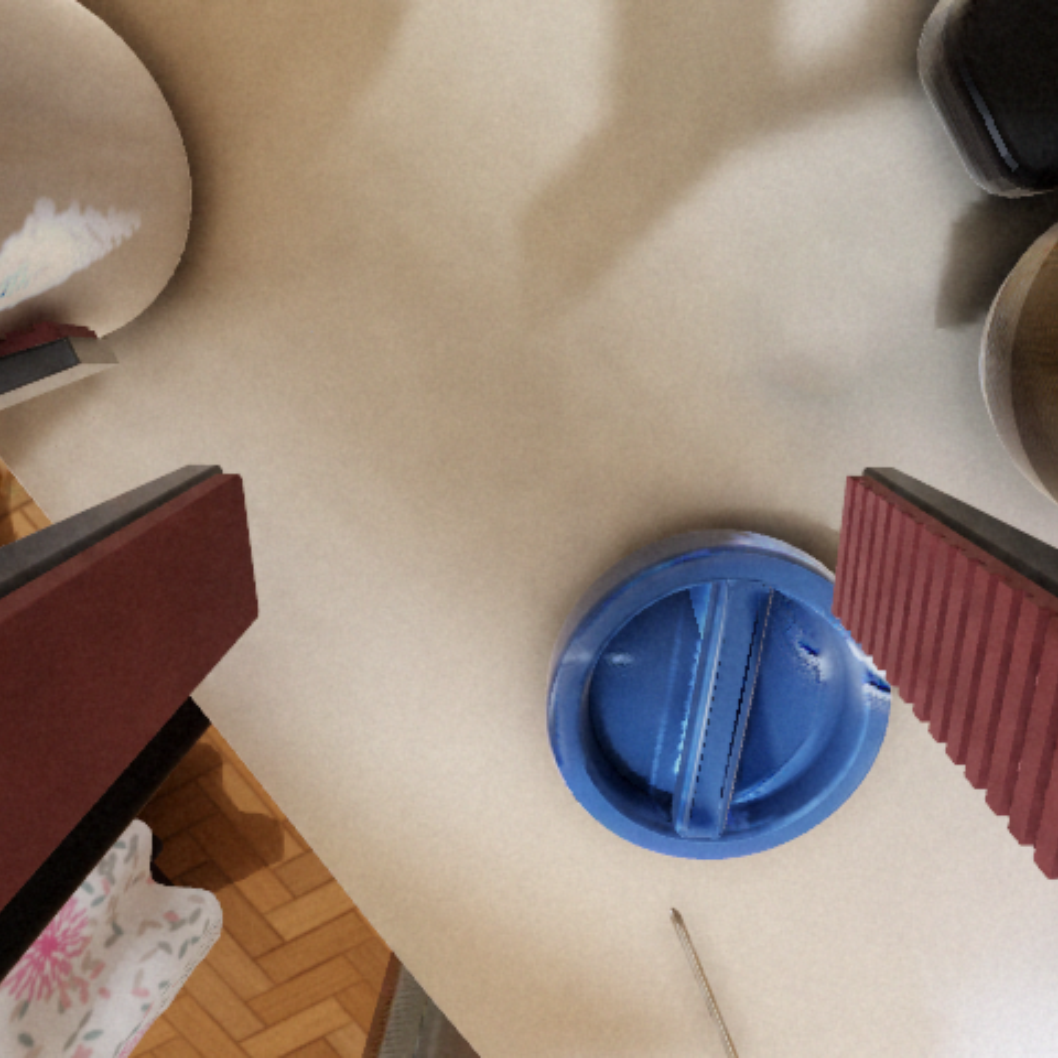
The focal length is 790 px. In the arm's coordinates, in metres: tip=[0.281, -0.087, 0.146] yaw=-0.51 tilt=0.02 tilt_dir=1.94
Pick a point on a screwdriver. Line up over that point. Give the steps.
Screwdriver: pixel (708, 1001)
Going straight down, the gripper lands at: (557, 441)
Error right in the image ≈ 0.045 m
Error up in the image ≈ -0.164 m
Image right, in the arm's axes = (cos(yaw), sin(yaw)) = (cos(-0.51), sin(-0.51)) = (0.873, -0.488)
Image up, in the arm's axes = (-sin(yaw), cos(yaw)) = (0.488, 0.873)
Move = error right · image right + error up · image up = 0.045 · (0.873, -0.488) + (-0.164) · (0.488, 0.873) = (-0.041, -0.165) m
New position = tip + move = (0.281, -0.087) + (-0.041, -0.165) = (0.240, -0.252) m
Distance to move = √((-0.041)² + (-0.165)²) = 0.170 m
Lined up already (within 0.02 m)? 0.170 ≥ 0.02, so no
